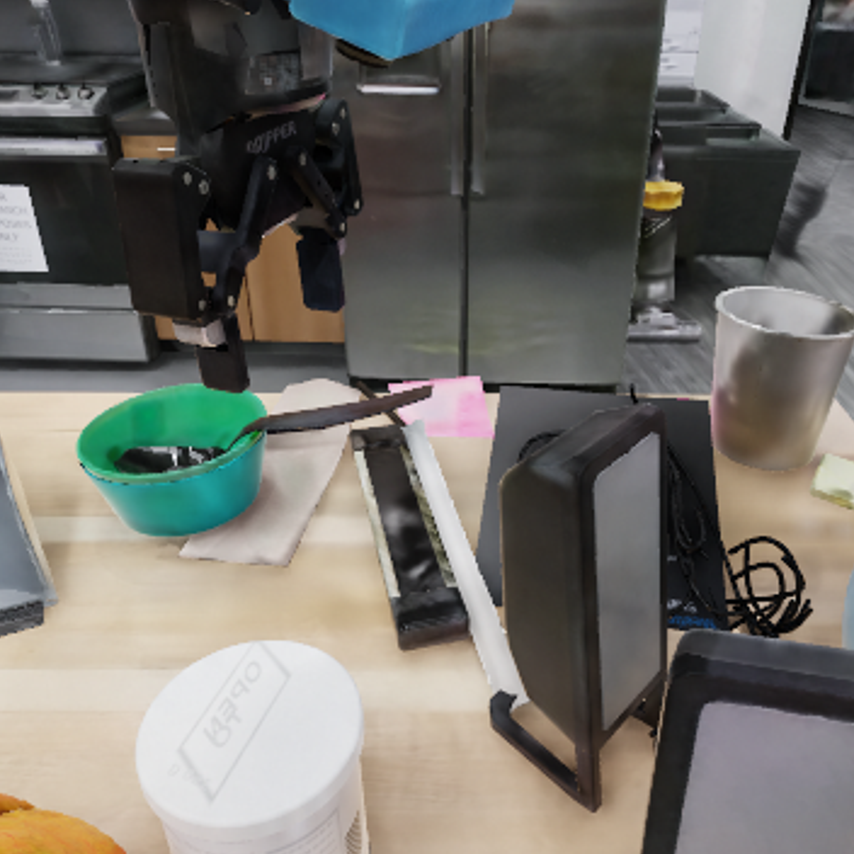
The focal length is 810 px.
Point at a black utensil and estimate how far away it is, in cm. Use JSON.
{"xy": [360, 408], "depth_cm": 50.9}
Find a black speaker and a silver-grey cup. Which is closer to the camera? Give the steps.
Black speaker: pixel (585, 668), depth: about 31.9 cm
Silver-grey cup: pixel (770, 428), depth: about 56.1 cm
Depths: 31.9 < 56.1
Answer: black speaker
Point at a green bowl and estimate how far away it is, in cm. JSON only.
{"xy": [178, 513], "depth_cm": 49.8}
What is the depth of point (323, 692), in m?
0.30
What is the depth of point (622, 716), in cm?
35.2
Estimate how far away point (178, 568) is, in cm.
49.2
